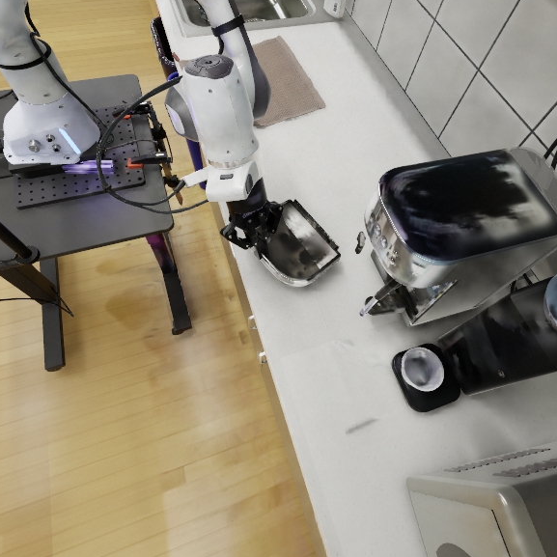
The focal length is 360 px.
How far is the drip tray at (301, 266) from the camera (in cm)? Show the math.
Real size ~ 14.9 cm
Opposite edges: (267, 270), (318, 223)
Size in the image = sqrt((318 - 267)**2 + (270 - 223)**2) = 69 px
Distance = focal length * real size / size in the image = 360 * 14.9 / 69 = 77.7 cm
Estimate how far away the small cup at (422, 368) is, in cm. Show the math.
Real size ~ 7.5 cm
Opposite edges: (422, 347), (422, 390)
Size in the image = 390 - 347 = 43 px
Distance = focal length * real size / size in the image = 360 * 7.5 / 43 = 62.8 cm
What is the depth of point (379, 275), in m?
0.78
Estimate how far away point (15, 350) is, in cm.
143.8
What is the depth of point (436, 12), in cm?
88.7
